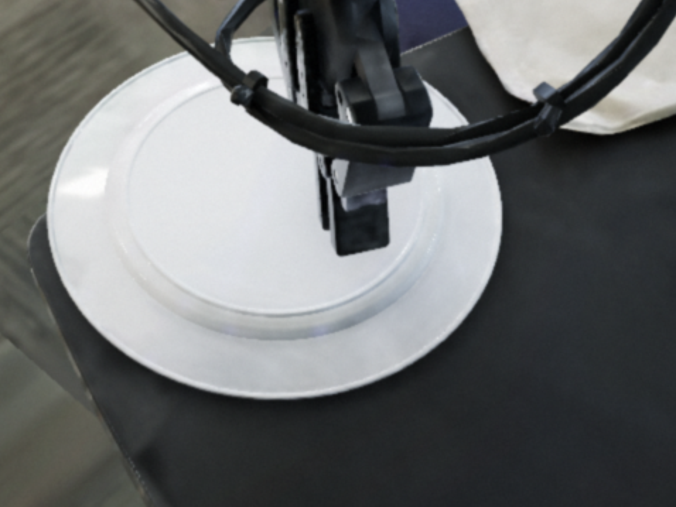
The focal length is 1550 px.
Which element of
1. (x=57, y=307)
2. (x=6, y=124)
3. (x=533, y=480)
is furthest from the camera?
(x=6, y=124)

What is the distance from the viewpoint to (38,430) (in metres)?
1.397

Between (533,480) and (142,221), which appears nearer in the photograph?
(533,480)

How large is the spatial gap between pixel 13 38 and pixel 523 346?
1.167 metres

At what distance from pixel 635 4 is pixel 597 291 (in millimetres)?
163

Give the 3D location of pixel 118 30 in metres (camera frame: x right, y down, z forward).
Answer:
(-0.240, -0.243, 1.683)

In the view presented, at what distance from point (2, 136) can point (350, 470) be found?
3.564 ft

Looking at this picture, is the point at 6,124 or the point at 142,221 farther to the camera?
the point at 6,124

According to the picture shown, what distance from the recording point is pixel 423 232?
636 mm

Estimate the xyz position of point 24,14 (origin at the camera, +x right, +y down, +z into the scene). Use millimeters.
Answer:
(-343, -262, 1693)

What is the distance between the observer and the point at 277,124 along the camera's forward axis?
0.393m

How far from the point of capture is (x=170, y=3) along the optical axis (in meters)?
1.709

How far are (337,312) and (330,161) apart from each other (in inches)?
2.99

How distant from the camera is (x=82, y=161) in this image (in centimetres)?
66.1

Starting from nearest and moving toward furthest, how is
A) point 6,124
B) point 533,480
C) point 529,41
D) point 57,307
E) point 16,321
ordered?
point 533,480, point 57,307, point 529,41, point 16,321, point 6,124

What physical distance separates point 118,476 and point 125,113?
2.464 ft

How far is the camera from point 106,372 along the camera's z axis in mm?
607

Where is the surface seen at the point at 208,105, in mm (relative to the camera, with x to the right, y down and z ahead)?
(-56, -64, 670)

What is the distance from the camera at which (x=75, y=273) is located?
629mm

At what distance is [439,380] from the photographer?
609 mm

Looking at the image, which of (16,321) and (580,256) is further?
(16,321)

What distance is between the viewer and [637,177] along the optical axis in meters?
0.671

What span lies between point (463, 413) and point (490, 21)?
0.672 feet
